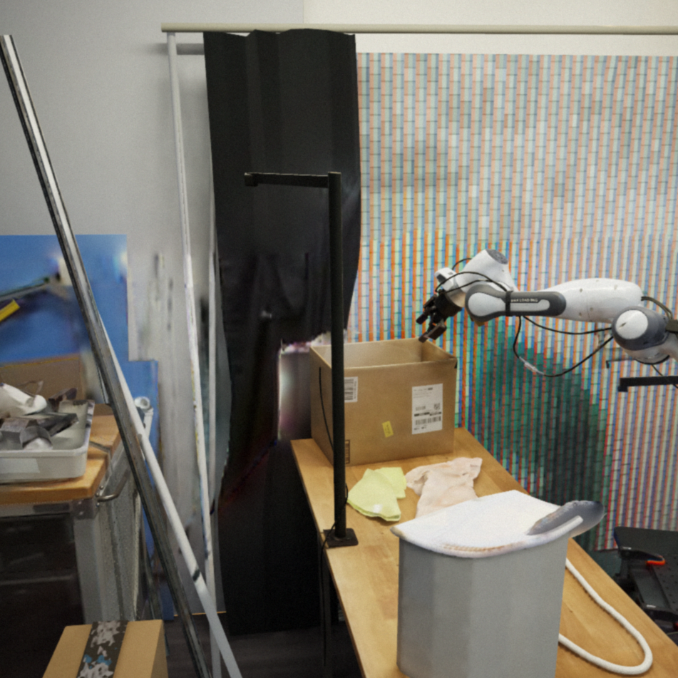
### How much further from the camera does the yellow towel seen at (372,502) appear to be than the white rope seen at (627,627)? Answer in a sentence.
The depth gap between the white rope seen at (627,627) and the farther yellow towel seen at (372,502) is 1.5 feet.

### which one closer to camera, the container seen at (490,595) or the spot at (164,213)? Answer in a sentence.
Depth-wise, of the container seen at (490,595) and the spot at (164,213), the nearer is the container seen at (490,595).

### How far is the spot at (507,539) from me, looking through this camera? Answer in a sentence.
The spot at (507,539) is at a depth of 3.5 feet.

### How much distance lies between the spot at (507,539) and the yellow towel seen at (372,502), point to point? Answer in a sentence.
A straight line from the spot at (507,539) to the yellow towel seen at (372,502) would be 2.4 feet long.

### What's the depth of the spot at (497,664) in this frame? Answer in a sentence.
From the viewpoint of this photo, the spot at (497,664) is 3.7 feet away.

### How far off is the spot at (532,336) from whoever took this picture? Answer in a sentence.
The spot at (532,336) lies at roughly 8.3 feet from the camera.

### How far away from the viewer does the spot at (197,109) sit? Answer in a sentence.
The image puts the spot at (197,109) at a depth of 7.4 feet.

